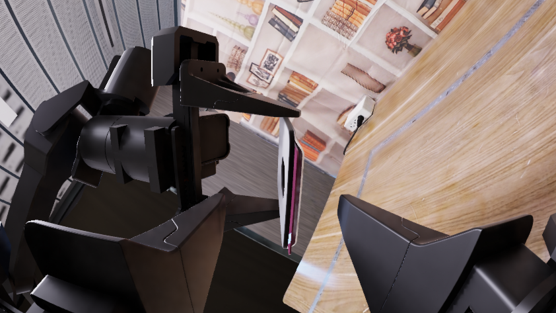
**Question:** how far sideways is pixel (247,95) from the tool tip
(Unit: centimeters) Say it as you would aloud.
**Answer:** left: two centimetres

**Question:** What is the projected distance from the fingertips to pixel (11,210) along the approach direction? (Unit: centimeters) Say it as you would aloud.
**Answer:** four centimetres

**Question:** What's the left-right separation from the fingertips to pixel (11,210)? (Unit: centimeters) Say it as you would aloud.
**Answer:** left: twenty-seven centimetres

